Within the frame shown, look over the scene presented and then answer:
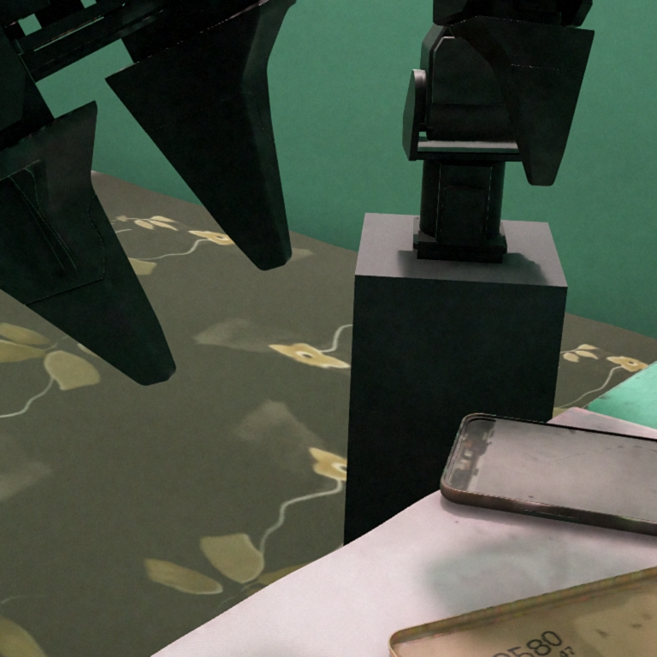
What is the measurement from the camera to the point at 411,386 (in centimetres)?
80.6

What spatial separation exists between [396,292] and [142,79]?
0.452 metres

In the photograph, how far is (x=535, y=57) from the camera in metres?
0.499

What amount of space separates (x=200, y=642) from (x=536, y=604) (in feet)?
0.409

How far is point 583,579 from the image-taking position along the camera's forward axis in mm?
456

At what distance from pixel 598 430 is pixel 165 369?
31.4 centimetres

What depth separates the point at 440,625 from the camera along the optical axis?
421 millimetres

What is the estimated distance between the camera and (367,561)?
1.518ft

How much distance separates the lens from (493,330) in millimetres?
785

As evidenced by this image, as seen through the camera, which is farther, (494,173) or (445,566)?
(494,173)

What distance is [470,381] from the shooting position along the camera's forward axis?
31.54 inches

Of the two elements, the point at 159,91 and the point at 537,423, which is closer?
the point at 159,91

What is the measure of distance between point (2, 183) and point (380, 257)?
0.553 m

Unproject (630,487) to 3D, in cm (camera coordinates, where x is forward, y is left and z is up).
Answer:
(50.8, -13.1, -6.9)

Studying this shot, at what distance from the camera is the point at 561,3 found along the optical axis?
527 mm

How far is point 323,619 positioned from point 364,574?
0.033m

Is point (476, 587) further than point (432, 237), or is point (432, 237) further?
point (432, 237)

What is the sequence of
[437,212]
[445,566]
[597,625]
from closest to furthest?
1. [597,625]
2. [445,566]
3. [437,212]

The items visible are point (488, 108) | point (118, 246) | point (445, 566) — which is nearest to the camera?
point (118, 246)

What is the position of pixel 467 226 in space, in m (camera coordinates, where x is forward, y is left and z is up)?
(0.793, -0.094, 0.069)

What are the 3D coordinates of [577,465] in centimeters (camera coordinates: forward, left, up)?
(52.4, -11.1, -6.1)

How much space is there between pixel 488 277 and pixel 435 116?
11.2 cm

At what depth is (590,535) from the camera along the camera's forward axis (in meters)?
0.485
